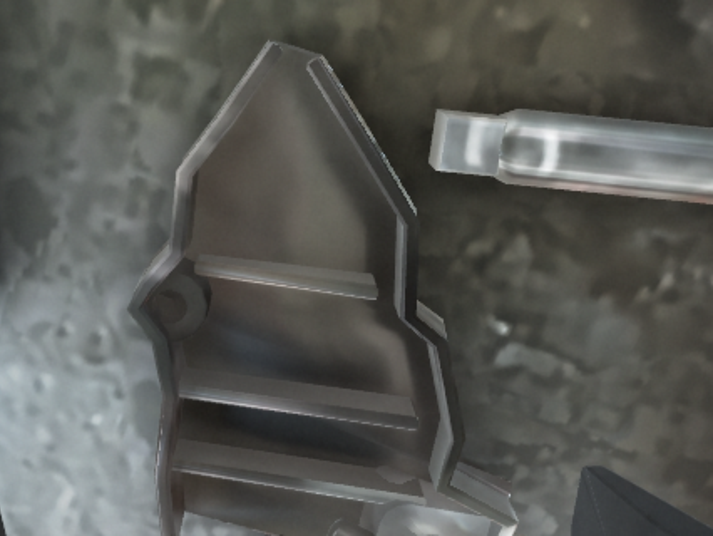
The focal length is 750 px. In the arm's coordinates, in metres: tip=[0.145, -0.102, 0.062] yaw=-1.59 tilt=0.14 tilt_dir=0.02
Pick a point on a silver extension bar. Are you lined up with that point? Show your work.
Silver extension bar: at (650, 170)
Spot straight below the gripper: (287, 346)
Offset right in the picture ≈ 0.078 m
Offset up in the picture ≈ 0.040 m
Picture right, in the arm's axes = (cos(yaw), sin(yaw)) = (cos(-1.59), sin(-1.59)) = (-0.019, -1.000)
Picture up, in the arm's axes = (-sin(yaw), cos(yaw)) = (1.000, -0.019)
Move = offset right * picture right + offset up * picture up = 0.078 * (-0.019, -1.000) + 0.040 * (1.000, -0.019) = (0.039, -0.079) m
New position = tip + move = (0.145, -0.102) + (0.039, -0.079) = (0.184, -0.181) m
Distance to move = sqrt(0.039^2 + (-0.079)^2) = 0.088 m
Lined up (within 0.02 m)? 0.088 >= 0.02, so no
